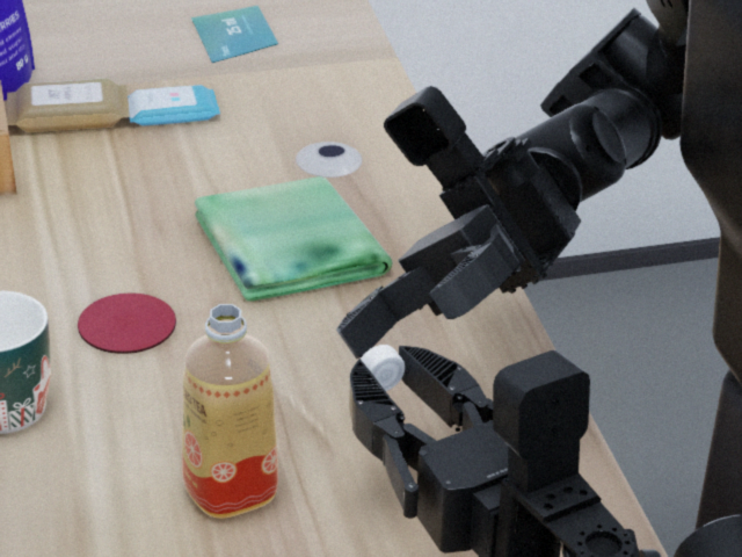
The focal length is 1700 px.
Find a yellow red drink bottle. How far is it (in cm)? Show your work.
Pixel: (242, 458)
Endpoints: (183, 411), (274, 411)
Apparent size = 274 - 183 = 91 px
True size ~ 7.5 cm
Distance from the camera = focal length * true size / apparent size = 1700 * 7.5 / 91 = 140.1 cm
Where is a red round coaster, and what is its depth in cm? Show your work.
Pixel: (122, 324)
Endpoints: (77, 323), (175, 323)
Apparent size = 175 - 77 = 98 px
True size ~ 9.2 cm
Distance from the camera = focal length * true size / apparent size = 1700 * 9.2 / 98 = 159.6 cm
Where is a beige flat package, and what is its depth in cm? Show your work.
Pixel: (38, 114)
Endpoints: (8, 108), (128, 101)
Apparent size = sqrt((128 - 8)**2 + (108 - 101)**2) = 120 px
True size ~ 13.3 cm
Distance from the camera = focal length * true size / apparent size = 1700 * 13.3 / 120 = 188.4 cm
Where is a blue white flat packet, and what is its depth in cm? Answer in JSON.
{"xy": [176, 110], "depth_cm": 190.5}
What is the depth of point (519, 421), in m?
0.942
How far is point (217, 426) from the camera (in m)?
1.338
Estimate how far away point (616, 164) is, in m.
1.456
